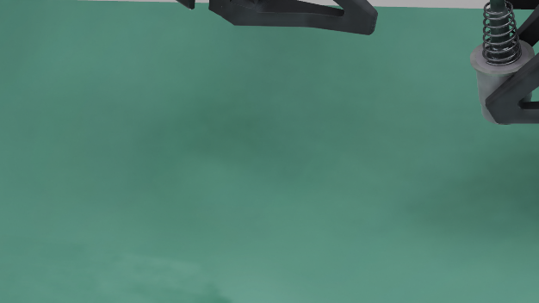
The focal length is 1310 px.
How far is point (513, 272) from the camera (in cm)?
65.2
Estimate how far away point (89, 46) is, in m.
0.911
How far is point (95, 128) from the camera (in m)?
0.830
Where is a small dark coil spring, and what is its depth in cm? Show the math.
Location: (516, 45)
Endpoints: (483, 33), (517, 33)
Size in pixels = 517 - 483 = 34 px
Real size ≈ 1.6 cm
Depth = focal length * real size / size in pixels = 1310 * 1.6 / 34 = 61.6 cm
